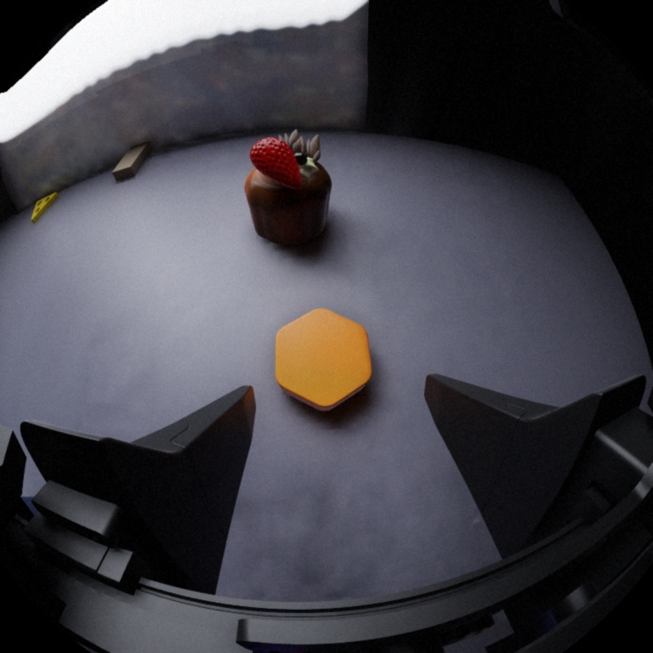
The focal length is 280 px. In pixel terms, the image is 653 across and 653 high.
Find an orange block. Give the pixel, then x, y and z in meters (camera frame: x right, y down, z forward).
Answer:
[326, 375], at (0.000, 0.023, 0.131)

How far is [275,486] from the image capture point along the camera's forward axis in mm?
121

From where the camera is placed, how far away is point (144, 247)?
0.590ft

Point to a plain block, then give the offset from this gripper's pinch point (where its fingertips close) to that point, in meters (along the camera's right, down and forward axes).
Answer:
(127, 169), offset (-0.222, -0.197, 0.108)

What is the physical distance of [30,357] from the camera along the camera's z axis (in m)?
0.134

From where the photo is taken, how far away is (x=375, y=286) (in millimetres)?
172

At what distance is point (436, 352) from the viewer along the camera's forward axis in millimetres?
155

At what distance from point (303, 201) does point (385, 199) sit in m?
0.091

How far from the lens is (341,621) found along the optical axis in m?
0.017

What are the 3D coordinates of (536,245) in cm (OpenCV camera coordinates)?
(20.1, -7.8, 20.5)

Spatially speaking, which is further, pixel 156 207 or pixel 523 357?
pixel 156 207

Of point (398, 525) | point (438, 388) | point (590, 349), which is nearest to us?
point (438, 388)

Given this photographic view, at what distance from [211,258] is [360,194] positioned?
129 millimetres

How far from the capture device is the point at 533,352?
158 millimetres

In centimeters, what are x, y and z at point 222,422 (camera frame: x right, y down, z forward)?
(-2.8, 2.6, 6.9)

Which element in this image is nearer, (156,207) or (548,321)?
(548,321)

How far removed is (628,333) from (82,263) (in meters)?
0.549

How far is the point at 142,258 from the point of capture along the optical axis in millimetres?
175

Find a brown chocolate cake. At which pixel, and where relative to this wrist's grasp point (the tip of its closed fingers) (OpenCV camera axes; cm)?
(290,183), offset (-2.6, -10.4, 3.1)

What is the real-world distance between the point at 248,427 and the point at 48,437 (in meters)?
0.067
